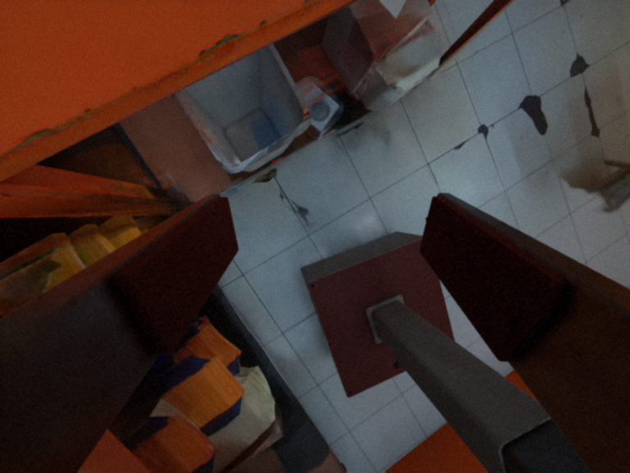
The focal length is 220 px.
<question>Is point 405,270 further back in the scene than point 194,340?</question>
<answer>Yes</answer>
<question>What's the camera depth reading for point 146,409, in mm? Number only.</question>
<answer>684</answer>
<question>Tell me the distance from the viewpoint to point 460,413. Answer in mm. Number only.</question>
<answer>494</answer>
